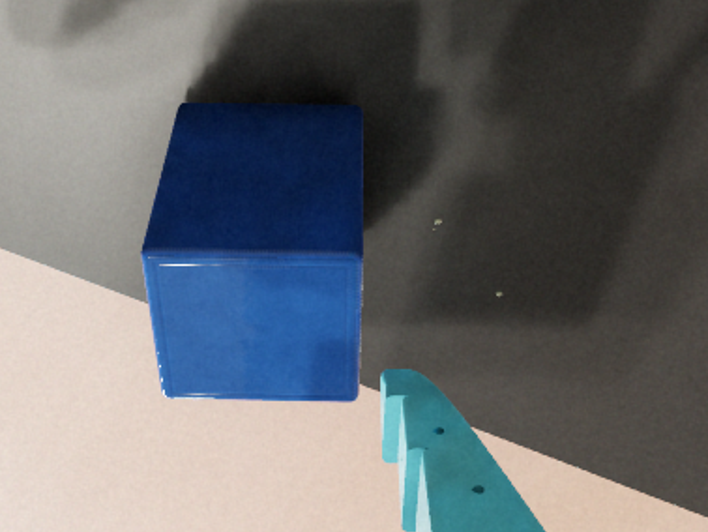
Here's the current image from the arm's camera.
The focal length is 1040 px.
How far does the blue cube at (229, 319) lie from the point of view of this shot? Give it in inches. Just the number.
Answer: 5.5
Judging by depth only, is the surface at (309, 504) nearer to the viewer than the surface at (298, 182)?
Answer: No
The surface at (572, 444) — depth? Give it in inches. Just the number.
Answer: 8.4
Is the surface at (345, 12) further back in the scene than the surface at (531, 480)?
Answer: No
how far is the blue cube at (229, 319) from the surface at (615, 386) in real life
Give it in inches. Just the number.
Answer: 3.6
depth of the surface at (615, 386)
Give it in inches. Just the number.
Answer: 7.9
